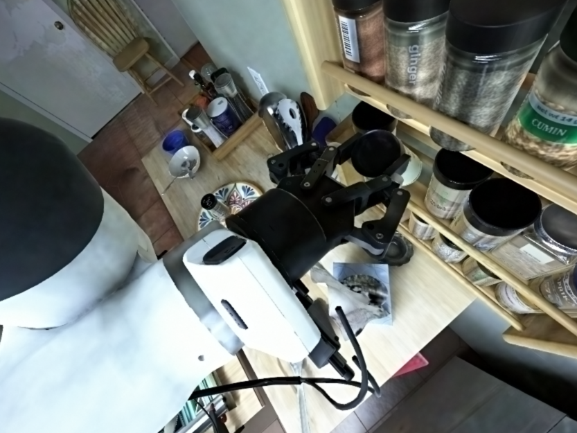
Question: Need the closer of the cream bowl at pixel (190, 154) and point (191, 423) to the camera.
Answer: point (191, 423)

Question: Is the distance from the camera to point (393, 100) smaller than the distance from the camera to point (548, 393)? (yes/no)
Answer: yes

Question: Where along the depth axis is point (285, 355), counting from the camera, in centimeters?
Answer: 13.3 cm

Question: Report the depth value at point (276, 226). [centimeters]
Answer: 18.3 cm

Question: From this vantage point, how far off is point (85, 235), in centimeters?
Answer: 13.2 cm

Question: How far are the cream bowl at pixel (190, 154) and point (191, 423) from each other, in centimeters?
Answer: 85.9 cm

